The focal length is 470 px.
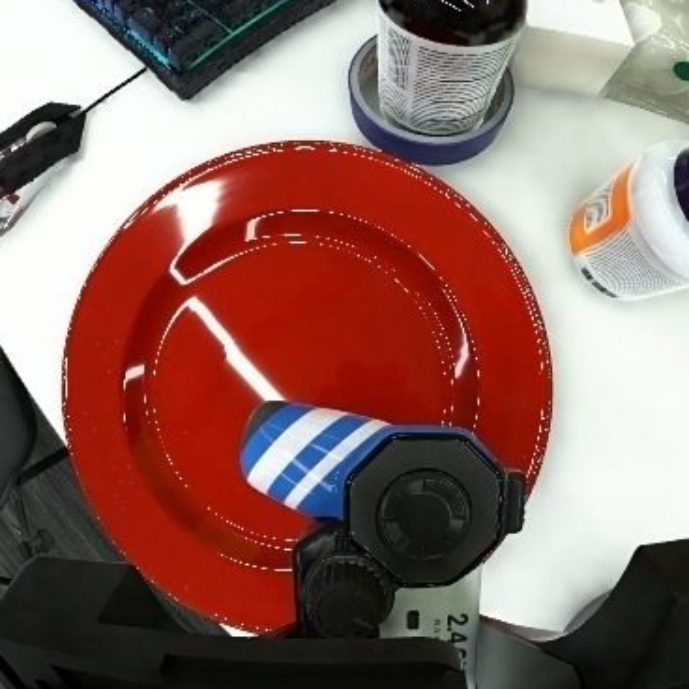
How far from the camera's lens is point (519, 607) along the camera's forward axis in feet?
0.73

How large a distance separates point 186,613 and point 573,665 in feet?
3.88

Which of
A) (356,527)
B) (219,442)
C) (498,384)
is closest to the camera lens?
(356,527)

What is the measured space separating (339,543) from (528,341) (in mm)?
140

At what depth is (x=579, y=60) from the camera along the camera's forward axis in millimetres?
204

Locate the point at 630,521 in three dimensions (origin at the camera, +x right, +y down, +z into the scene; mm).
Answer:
(167, 97, 221)

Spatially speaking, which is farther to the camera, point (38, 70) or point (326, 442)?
point (38, 70)

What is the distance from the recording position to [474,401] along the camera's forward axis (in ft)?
0.73

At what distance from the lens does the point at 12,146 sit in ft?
0.79

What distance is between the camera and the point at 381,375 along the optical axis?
0.23m

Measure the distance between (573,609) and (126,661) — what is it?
274mm

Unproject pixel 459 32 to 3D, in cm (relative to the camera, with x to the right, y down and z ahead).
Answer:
(3.8, -11.7, 14.4)

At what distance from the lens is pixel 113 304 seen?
235 millimetres

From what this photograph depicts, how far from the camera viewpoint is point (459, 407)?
0.745 ft

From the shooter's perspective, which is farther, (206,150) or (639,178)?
(206,150)

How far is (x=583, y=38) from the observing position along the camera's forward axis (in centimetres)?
18.4
